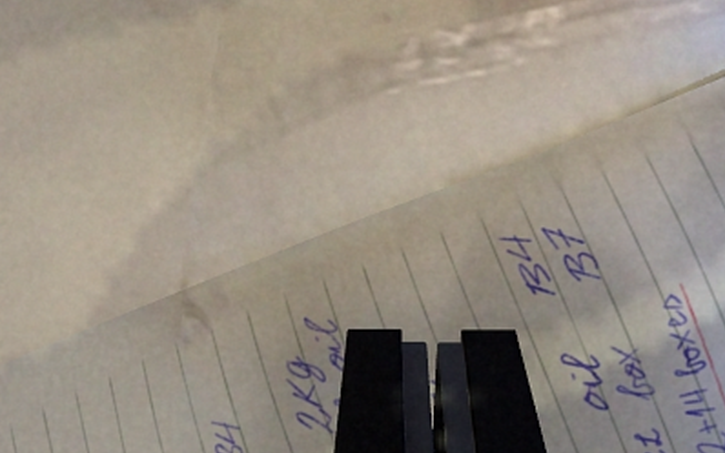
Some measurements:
Does pixel column 73, row 188 appear closer to the camera than pixel column 602, row 392 in this picture?
no
Pixel column 215, row 313 — depth? Measure in millimetres.
The picture puts pixel column 215, row 313 at a depth of 152 mm.
So how far away from us is pixel column 188, row 382 in this picture? Measure in millimetres.
The camera's distance to pixel column 188, row 382 comes out to 150 mm.
